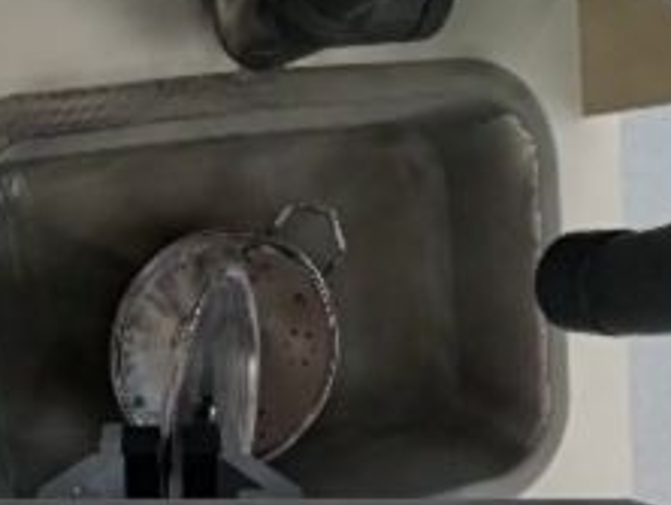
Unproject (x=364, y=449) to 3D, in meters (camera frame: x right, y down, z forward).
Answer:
(0.012, 0.091, 0.363)

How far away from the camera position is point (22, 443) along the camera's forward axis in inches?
11.67

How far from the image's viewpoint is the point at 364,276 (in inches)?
14.86

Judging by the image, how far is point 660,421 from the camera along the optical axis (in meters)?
1.42

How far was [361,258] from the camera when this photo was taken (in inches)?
14.80

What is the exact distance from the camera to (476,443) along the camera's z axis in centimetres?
36.0

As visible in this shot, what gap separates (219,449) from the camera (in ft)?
0.59

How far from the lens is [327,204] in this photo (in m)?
0.37

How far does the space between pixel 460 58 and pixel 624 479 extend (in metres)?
0.20

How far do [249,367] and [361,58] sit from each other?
11.8 cm

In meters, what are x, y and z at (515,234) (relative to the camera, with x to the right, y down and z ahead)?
(0.072, -0.006, 0.345)

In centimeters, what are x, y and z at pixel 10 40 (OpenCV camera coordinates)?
(-10.0, -6.6, 22.9)

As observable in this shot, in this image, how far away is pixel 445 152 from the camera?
37.9 centimetres

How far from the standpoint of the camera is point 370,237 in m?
0.38
